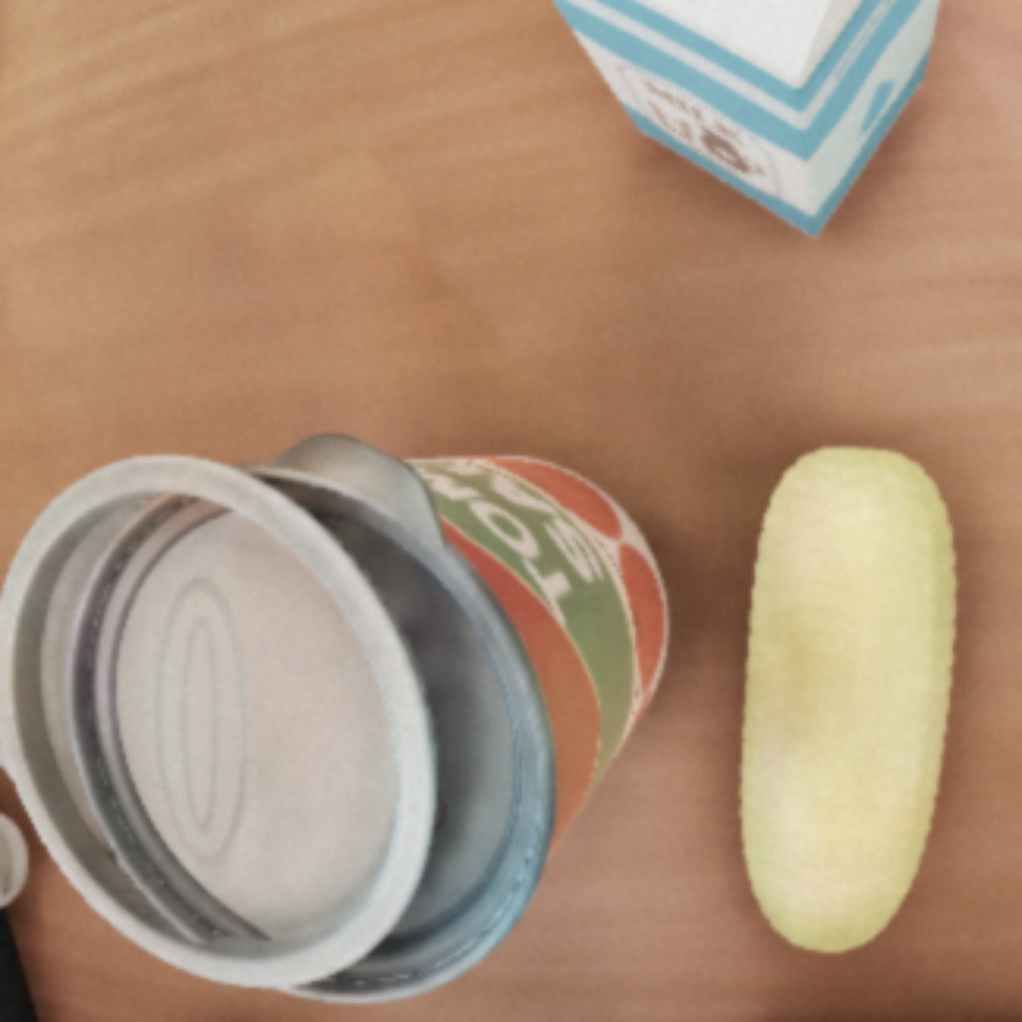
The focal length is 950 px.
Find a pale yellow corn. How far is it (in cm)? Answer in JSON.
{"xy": [844, 775], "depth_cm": 13.4}
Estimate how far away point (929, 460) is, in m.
0.15
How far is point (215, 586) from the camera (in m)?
0.10
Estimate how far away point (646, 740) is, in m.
0.17
